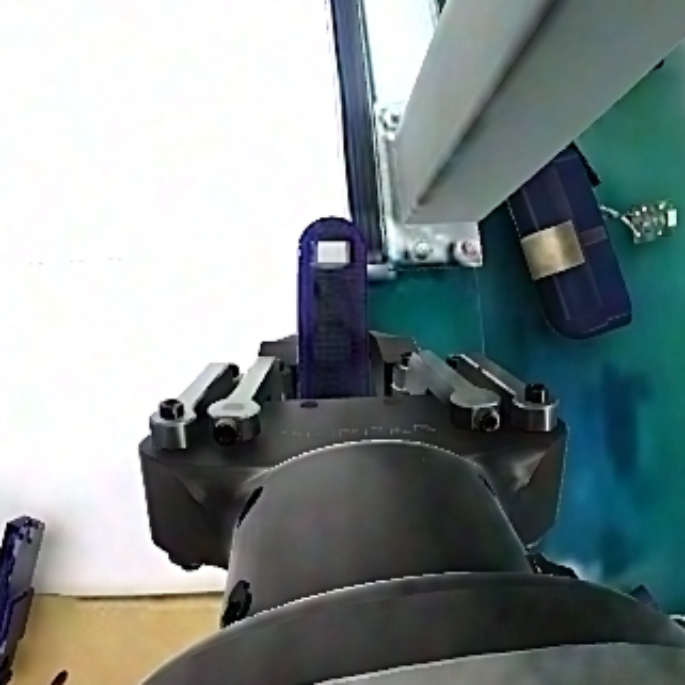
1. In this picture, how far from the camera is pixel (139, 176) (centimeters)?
26.5 cm.
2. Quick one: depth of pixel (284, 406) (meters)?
0.146 m.
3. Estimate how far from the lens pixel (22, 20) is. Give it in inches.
10.5 in.
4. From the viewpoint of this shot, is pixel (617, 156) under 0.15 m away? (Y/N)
N.
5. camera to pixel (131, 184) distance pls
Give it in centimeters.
26.5 cm.
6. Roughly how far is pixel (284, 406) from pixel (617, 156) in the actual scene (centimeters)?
26.4 cm.
